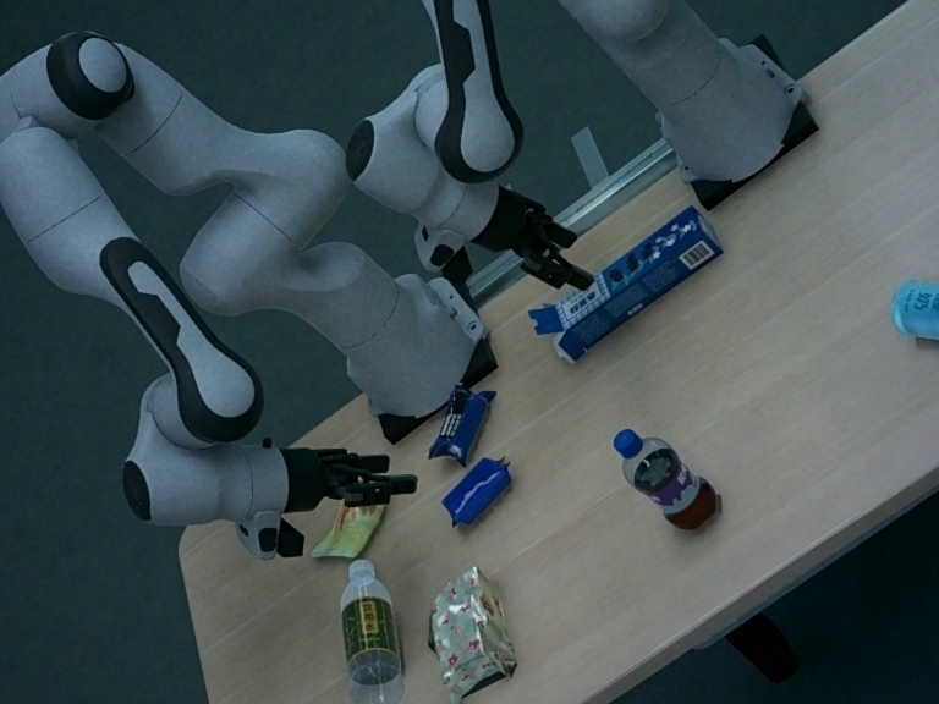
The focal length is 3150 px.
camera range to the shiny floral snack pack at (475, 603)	12 ft
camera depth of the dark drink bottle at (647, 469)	11 ft
